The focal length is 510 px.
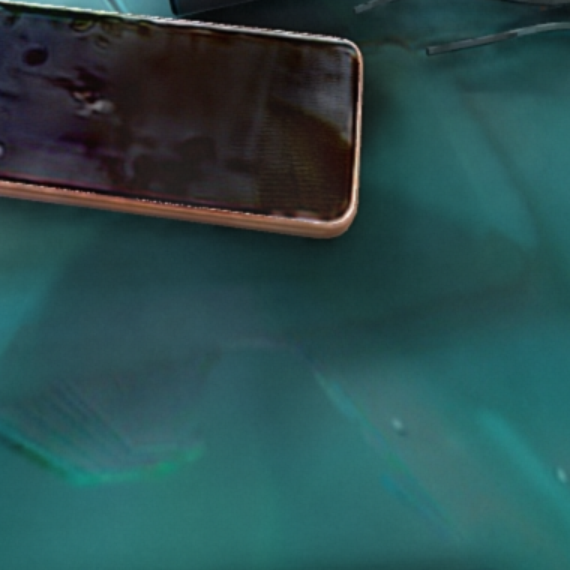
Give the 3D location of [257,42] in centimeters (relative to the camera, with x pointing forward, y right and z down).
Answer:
(16.9, -1.0, -8.7)

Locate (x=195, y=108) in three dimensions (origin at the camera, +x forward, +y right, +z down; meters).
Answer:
(0.158, -0.030, -0.059)

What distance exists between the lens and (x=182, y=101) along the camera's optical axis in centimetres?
15.9

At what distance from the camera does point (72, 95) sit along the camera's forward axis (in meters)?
0.155

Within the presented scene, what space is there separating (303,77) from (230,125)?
0.032m

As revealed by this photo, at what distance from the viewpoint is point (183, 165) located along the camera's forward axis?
152 mm

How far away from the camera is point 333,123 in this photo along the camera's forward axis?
0.162 metres

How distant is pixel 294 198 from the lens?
0.153 meters

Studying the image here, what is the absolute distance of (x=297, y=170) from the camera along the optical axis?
15.6cm

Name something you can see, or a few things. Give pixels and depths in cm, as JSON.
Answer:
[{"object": "phone", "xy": [183, 152], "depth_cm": 15.3}]

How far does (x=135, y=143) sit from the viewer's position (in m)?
0.153

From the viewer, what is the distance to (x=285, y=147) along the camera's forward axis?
0.157 m
